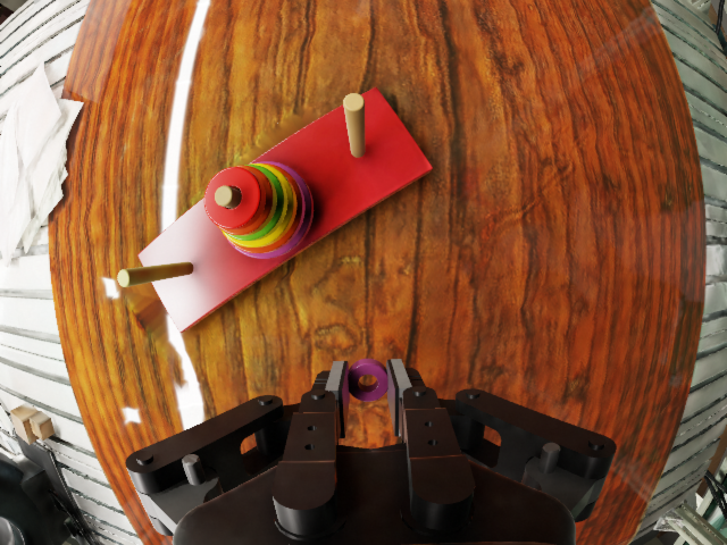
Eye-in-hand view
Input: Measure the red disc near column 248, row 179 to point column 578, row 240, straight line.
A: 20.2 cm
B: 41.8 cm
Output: A
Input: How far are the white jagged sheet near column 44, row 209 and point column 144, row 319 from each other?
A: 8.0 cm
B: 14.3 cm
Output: B
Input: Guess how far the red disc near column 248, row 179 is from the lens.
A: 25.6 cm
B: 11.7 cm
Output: B
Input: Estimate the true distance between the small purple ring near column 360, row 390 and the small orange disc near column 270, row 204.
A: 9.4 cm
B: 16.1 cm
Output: A
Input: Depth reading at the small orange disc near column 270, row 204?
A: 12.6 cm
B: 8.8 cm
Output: A
